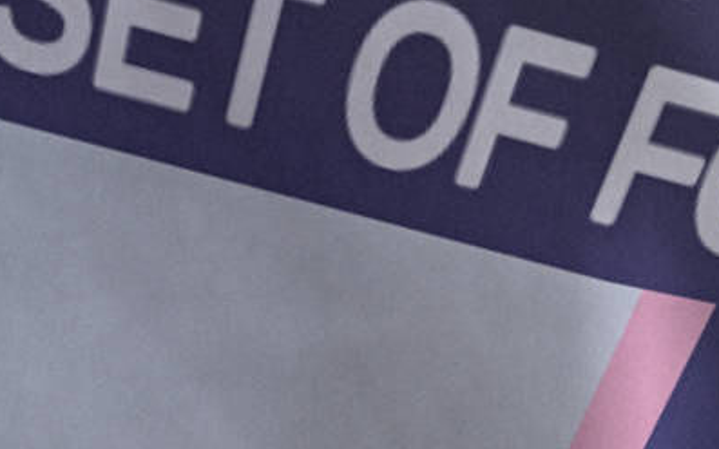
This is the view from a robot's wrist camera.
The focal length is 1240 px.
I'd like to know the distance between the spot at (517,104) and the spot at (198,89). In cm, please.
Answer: Around 2 cm, point to point.
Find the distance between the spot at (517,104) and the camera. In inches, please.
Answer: About 3 in from the camera.
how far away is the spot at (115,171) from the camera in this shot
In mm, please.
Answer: The depth is 82 mm.
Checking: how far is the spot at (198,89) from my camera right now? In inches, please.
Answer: 3 in from the camera.
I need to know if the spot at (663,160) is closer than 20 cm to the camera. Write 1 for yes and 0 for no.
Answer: 1
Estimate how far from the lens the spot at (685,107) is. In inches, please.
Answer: It's roughly 3 in from the lens.
